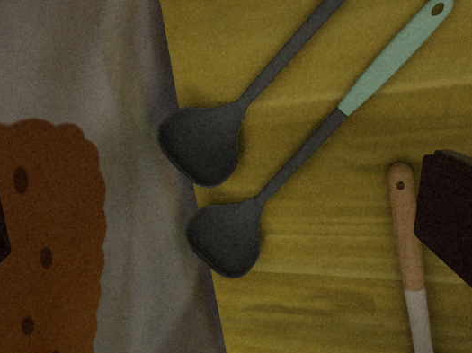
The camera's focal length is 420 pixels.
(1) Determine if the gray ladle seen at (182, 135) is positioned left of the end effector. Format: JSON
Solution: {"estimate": true}
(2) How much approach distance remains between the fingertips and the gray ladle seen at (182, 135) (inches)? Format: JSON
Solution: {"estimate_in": 13.2}
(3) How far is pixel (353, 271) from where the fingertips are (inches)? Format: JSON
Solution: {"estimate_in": 14.9}
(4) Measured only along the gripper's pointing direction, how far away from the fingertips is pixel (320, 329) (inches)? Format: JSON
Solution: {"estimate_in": 12.6}
